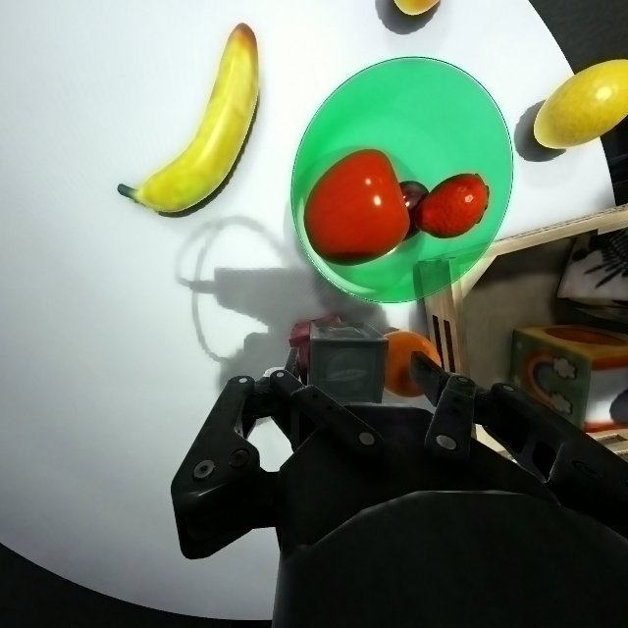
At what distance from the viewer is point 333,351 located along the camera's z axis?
0.143m

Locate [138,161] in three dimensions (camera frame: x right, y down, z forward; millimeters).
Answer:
(-181, -158, 207)

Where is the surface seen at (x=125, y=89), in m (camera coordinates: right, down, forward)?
(-0.182, -0.216, 0.193)

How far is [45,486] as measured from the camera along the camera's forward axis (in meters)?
0.309

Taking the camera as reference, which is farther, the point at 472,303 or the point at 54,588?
the point at 54,588

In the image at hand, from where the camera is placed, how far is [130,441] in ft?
0.947

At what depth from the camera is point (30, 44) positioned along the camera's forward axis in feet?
0.607

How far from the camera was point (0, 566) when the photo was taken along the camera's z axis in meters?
0.402

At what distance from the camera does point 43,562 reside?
1.147 ft

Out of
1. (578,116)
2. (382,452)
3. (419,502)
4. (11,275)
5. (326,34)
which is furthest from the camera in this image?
(11,275)

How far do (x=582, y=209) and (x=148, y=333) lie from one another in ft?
1.697

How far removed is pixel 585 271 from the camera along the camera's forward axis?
20.2cm

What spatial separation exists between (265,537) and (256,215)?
494 mm

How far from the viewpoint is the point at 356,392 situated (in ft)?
0.490

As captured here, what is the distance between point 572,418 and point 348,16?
0.425 m

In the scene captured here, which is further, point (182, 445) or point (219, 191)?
point (182, 445)

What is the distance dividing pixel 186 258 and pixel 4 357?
283mm
